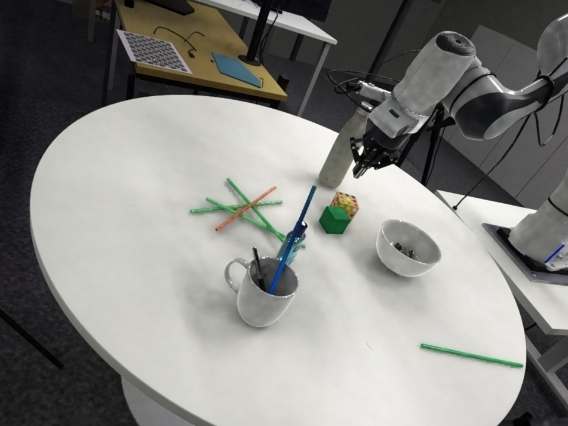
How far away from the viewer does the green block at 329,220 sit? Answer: 987 mm
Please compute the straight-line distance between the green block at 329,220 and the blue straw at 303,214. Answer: 290 mm
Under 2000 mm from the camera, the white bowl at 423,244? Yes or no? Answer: yes
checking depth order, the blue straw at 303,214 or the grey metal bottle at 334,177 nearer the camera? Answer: the blue straw
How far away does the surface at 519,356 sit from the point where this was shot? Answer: 894 mm
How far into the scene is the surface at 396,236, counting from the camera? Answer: 1028 mm
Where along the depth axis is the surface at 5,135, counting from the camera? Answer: 1993 mm
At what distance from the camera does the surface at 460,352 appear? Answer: 826 mm
